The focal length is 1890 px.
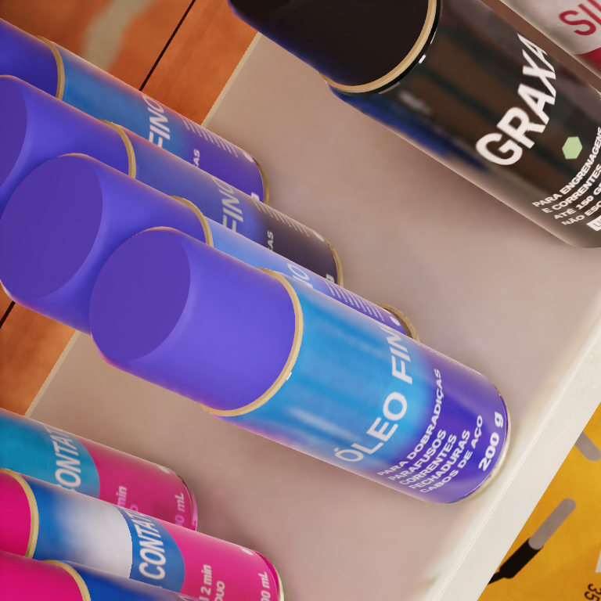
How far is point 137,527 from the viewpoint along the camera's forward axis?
74.3 cm

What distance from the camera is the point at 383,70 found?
630 millimetres

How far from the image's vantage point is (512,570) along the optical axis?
947mm

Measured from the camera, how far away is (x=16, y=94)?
710 millimetres

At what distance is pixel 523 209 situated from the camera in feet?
2.37

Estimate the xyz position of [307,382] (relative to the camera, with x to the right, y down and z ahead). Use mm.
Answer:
(2, 29, 660)

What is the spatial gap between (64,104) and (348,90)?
0.450 ft

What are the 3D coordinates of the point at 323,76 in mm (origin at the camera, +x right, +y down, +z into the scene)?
(8, -77, 650)

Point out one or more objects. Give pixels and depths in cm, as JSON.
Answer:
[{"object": "blue spray can", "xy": [365, 425], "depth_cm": 69.0}]

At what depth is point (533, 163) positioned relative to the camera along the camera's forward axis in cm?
68.8

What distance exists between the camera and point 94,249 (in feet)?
2.15

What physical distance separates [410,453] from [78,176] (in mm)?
163

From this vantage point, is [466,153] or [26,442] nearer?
[466,153]

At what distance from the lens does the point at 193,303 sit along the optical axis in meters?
0.62

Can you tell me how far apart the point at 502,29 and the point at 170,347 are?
0.534 feet

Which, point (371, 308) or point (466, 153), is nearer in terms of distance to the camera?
point (466, 153)

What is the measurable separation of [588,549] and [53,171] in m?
0.37

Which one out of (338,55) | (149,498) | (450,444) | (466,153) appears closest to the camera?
(338,55)
